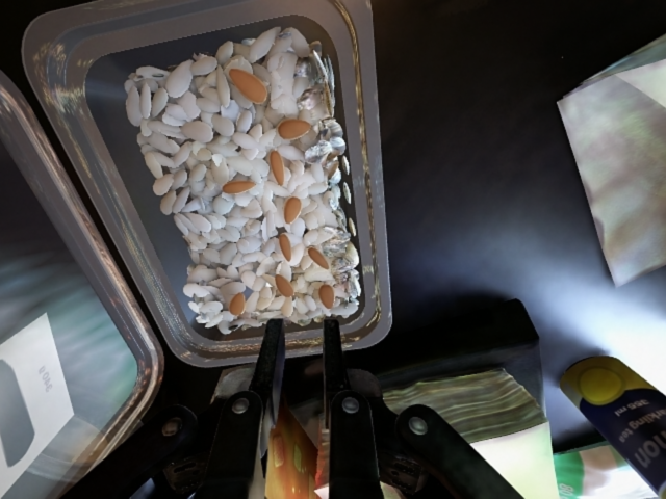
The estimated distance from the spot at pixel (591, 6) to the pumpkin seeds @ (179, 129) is 23.3 cm.
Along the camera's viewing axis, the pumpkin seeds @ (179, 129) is 13.3 cm out.
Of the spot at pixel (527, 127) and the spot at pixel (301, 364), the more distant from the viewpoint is the spot at pixel (301, 364).
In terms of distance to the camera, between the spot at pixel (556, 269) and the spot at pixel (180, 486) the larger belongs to the spot at pixel (556, 269).
